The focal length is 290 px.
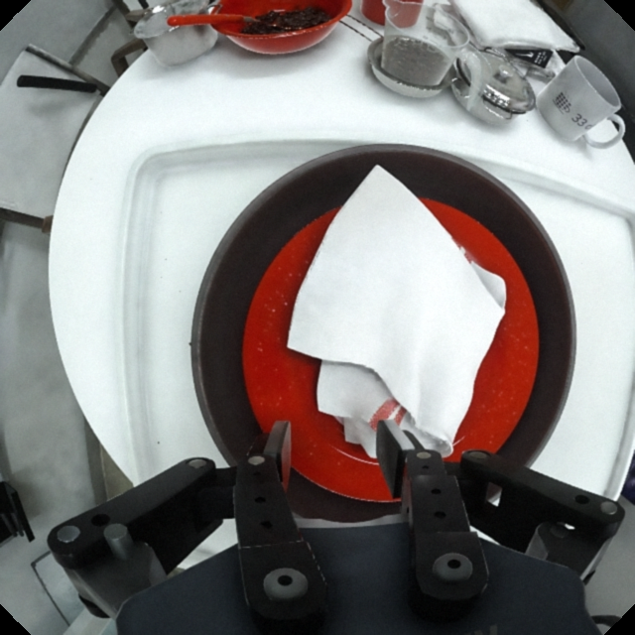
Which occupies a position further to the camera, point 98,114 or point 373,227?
point 98,114

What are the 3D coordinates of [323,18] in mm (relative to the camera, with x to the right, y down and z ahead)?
(8, -363, 225)

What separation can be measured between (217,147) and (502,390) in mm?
335

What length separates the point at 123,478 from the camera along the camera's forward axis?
97.6cm

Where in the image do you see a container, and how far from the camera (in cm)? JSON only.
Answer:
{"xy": [168, 47], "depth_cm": 21.0}

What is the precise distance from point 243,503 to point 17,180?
86.9 centimetres

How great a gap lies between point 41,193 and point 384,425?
2.892 ft

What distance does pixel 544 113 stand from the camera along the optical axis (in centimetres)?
23.5

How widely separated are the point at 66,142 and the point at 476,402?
3.365 ft

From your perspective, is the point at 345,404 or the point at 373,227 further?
the point at 345,404

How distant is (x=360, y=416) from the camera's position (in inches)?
8.10

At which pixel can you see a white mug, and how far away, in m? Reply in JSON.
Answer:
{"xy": [561, 109], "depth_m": 0.206}

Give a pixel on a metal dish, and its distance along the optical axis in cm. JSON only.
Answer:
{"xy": [408, 90], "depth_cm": 23.5}

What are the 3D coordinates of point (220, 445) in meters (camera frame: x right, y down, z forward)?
(-0.069, 0.091, 0.188)

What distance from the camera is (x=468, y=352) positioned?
0.213m

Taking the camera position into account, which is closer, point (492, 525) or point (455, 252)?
point (492, 525)

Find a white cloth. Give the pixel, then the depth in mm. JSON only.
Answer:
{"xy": [404, 365], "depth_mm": 196}

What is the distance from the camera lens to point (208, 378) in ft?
0.650

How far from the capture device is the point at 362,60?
0.248m

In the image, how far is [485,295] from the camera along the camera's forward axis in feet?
0.683

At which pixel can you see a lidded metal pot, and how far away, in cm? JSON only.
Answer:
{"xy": [511, 96], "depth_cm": 19.3}

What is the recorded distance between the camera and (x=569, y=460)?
9.48 inches

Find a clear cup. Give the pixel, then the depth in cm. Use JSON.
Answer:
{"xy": [421, 42], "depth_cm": 16.2}
